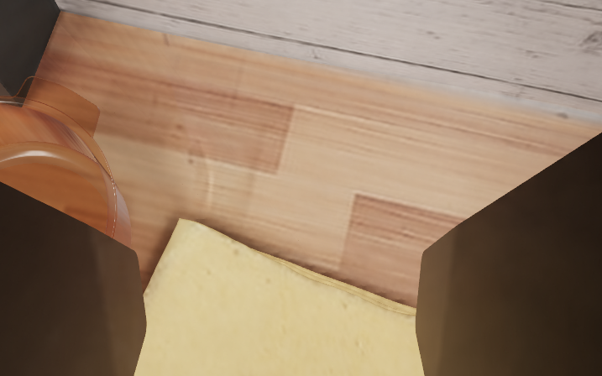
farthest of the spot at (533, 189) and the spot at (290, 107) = spot at (290, 107)
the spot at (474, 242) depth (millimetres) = 59
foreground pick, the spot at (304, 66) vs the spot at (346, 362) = spot at (346, 362)
